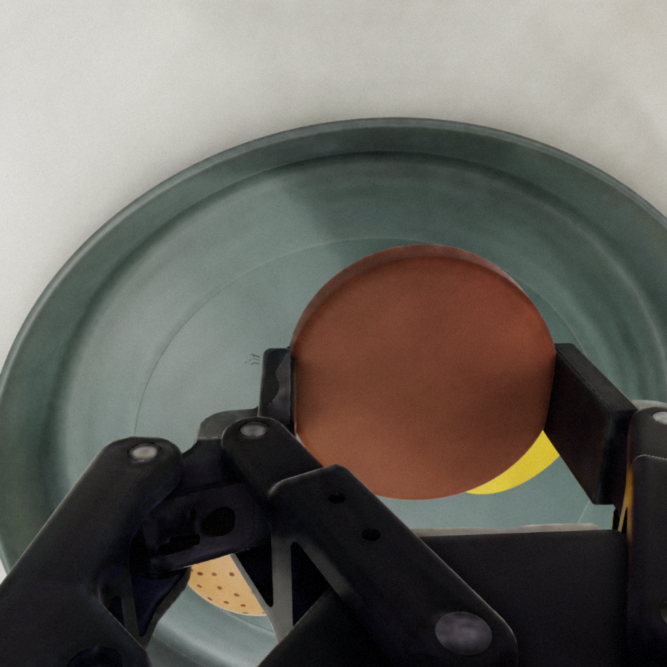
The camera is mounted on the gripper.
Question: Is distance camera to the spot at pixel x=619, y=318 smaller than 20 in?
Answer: Yes

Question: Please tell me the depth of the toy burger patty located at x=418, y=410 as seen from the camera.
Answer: I'd estimate 6.4 in.

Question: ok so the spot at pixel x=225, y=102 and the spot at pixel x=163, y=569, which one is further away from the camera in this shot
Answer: Looks like the spot at pixel x=225, y=102.

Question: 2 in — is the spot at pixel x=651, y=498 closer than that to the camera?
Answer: No

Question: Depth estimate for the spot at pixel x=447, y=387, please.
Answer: 6.3 in or so.

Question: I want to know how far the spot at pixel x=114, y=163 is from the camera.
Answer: It's roughly 8.5 in from the lens.

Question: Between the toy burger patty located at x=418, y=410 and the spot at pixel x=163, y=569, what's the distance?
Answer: Looks like 2.8 in.

